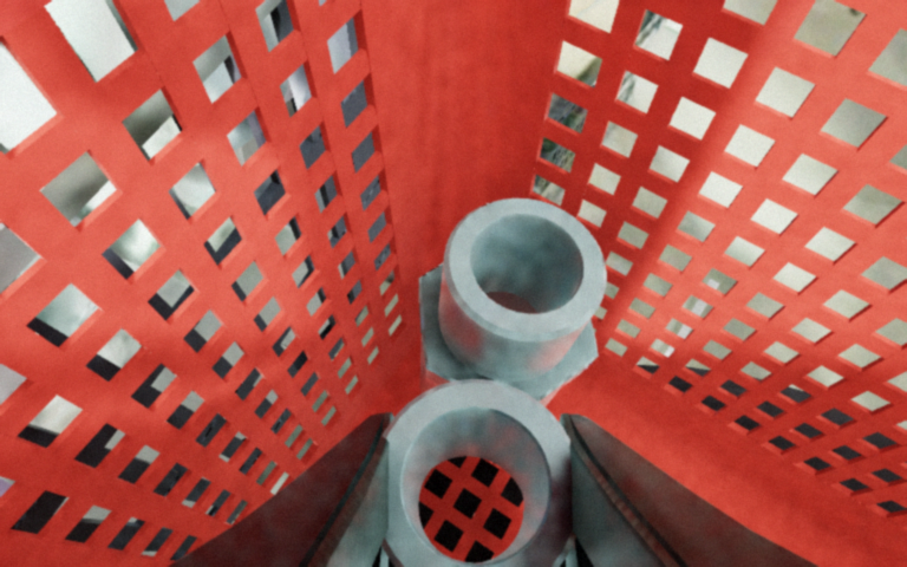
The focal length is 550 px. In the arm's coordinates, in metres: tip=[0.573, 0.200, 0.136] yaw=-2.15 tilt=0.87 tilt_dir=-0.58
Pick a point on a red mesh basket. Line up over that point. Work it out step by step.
Red mesh basket: at (477, 108)
Where the gripper would land: (462, 500)
Gap right in the picture ≈ 0.001 m
Gap up in the picture ≈ 0.053 m
Picture right, in the arm's axes = (cos(yaw), sin(yaw)) = (cos(-2.15), sin(-2.15)) = (-0.547, -0.837)
Picture up, in the arm's axes = (-sin(yaw), cos(yaw)) = (0.837, -0.547)
Move = gap right · picture right + gap up · picture up = 0.001 · (-0.547, -0.837) + 0.053 · (0.837, -0.547) = (0.044, -0.030) m
Goal = tip + move = (0.573, 0.200) + (0.044, -0.030) = (0.617, 0.170) m
Distance to move = √(0.044² + (-0.030)²) = 0.053 m
Already lined up (within 0.02 m)? 0.053 ≥ 0.02, so no
